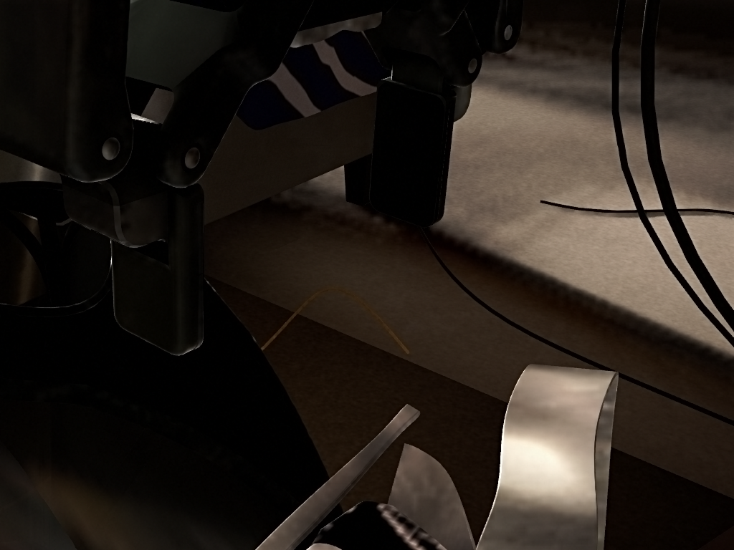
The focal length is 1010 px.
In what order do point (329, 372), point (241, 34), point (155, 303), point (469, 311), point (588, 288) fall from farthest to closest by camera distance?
point (588, 288), point (469, 311), point (329, 372), point (155, 303), point (241, 34)

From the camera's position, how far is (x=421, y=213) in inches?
10.95

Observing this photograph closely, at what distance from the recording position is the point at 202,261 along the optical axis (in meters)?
0.204

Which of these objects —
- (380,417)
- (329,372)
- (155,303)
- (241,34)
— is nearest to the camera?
(241,34)

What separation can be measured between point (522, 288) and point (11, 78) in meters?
1.672

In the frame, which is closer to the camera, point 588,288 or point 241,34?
point 241,34

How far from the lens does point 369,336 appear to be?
5.272 feet

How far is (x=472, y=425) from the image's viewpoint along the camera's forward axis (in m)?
1.400

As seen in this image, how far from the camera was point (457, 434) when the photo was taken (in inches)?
54.23

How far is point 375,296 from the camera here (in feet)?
5.705

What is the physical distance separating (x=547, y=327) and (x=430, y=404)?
0.331 metres

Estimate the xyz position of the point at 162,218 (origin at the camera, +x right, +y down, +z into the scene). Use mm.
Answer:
(-39, -11, 194)

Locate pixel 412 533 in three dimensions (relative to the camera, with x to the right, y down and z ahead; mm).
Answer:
(16, 91, 358)

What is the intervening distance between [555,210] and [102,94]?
205.6 centimetres

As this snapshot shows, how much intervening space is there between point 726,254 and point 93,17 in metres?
2.003

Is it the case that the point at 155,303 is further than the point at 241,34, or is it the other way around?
the point at 155,303

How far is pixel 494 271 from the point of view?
1.863 metres

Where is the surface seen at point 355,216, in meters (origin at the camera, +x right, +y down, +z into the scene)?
(-0.023, -0.119, 2.058)

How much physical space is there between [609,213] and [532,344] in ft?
2.156

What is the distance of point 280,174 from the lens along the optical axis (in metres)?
1.791

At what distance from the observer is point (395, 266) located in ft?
6.078

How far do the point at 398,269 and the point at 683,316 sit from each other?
505 millimetres

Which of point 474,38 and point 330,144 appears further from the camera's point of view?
point 330,144
